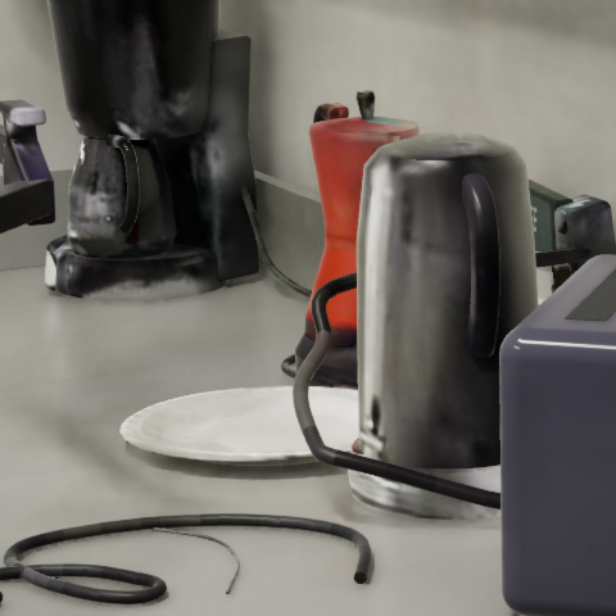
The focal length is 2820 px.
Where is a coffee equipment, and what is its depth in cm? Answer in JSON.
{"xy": [108, 182], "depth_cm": 281.2}
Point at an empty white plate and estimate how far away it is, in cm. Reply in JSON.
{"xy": [180, 429], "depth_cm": 232.9}
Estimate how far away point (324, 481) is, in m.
2.18
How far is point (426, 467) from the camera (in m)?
2.09
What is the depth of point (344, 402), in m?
2.36
